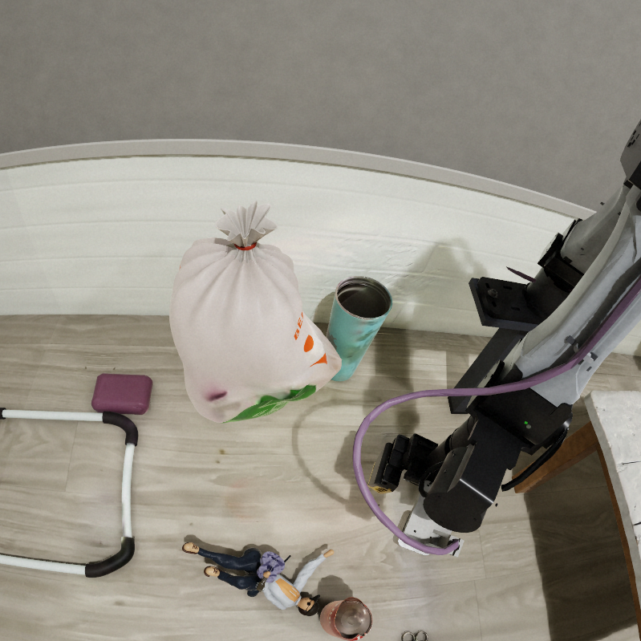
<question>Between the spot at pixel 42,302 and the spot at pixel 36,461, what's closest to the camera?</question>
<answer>spot at pixel 36,461</answer>
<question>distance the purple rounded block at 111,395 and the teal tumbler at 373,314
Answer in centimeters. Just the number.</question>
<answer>48.0</answer>
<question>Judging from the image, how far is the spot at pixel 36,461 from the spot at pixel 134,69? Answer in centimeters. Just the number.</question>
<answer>64.1</answer>
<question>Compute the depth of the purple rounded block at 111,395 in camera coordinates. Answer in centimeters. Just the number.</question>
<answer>69.4</answer>
